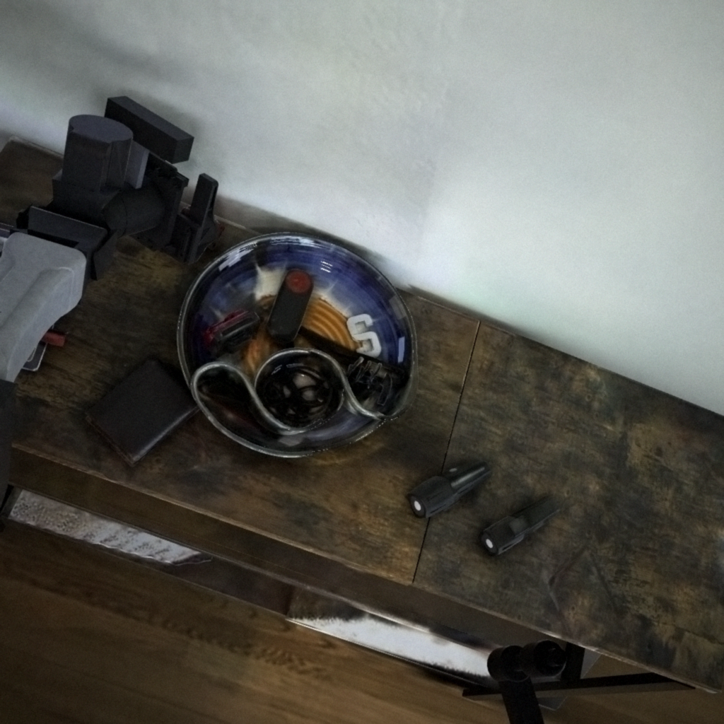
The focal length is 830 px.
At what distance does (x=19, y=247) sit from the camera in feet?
2.25

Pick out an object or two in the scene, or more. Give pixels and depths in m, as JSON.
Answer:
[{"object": "black torch", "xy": [453, 484], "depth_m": 0.937}, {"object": "white hook", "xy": [367, 318], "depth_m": 1.013}]

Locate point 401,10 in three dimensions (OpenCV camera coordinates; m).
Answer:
(0.033, -0.295, 0.698)

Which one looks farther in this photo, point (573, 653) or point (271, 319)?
point (573, 653)

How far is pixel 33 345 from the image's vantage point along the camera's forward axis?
662mm

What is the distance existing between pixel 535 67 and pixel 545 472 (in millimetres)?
496

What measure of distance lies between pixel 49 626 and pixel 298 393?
85.8 centimetres

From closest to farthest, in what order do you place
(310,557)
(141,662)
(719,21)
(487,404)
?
1. (719,21)
2. (487,404)
3. (310,557)
4. (141,662)

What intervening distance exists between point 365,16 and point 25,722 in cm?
129.8

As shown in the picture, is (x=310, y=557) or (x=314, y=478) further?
(x=310, y=557)

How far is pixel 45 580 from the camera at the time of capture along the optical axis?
1.52 meters

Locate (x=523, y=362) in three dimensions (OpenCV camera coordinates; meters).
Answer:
(0.207, 0.000, 1.065)

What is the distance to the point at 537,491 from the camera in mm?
999

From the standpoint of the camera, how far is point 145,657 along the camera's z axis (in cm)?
151.2

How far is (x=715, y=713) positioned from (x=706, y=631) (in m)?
0.92

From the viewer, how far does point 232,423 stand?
0.91 meters

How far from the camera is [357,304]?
1.02 m

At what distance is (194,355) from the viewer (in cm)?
93.4
